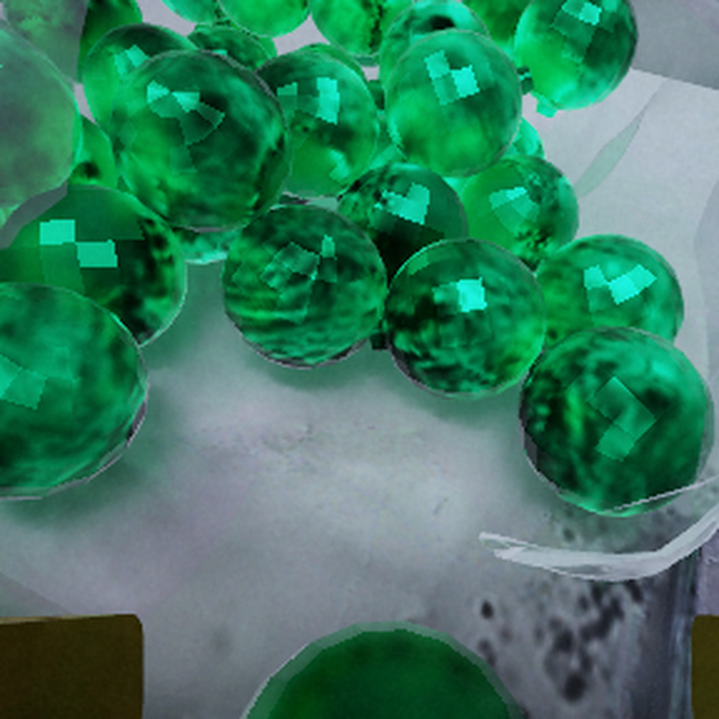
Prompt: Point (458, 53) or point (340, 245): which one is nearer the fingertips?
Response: point (340, 245)

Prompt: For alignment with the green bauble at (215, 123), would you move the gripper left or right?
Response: left

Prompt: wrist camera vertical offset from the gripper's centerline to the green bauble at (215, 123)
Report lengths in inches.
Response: up 3.9 in

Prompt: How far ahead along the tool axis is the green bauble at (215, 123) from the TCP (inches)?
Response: 3.1 in

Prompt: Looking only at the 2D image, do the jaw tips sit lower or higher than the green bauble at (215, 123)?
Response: lower

